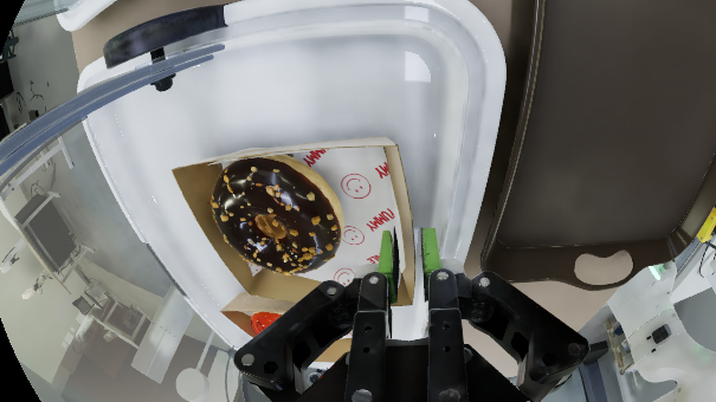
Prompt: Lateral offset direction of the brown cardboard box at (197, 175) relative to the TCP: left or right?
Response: left

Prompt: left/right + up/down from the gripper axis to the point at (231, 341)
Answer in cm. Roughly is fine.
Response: left by 25cm, down by 26cm

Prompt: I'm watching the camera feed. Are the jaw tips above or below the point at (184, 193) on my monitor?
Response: below

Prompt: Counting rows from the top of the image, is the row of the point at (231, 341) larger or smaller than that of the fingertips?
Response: larger

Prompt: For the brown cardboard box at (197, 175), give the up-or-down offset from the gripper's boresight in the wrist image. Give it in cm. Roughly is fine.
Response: up by 4cm

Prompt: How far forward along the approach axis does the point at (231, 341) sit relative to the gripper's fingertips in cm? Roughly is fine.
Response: 5cm

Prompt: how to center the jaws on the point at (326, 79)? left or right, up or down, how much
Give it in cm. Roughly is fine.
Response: left by 5cm, up by 9cm

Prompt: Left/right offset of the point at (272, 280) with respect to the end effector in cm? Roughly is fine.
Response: left by 11cm

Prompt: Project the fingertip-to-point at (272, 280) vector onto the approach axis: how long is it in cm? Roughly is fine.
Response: 2cm

